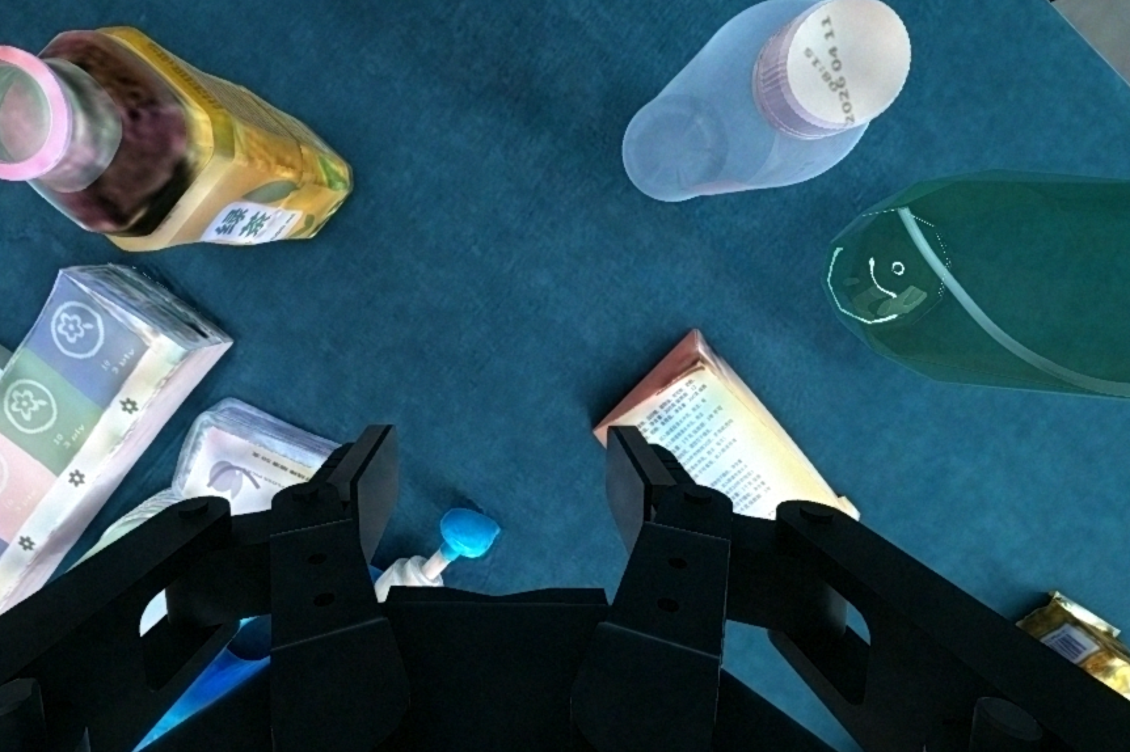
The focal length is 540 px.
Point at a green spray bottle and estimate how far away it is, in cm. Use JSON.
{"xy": [964, 248], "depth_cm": 20.4}
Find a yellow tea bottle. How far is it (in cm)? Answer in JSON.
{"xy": [97, 160], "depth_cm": 15.1}
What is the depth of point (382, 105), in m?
0.307
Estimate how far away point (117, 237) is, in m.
0.181
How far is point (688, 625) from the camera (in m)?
0.060
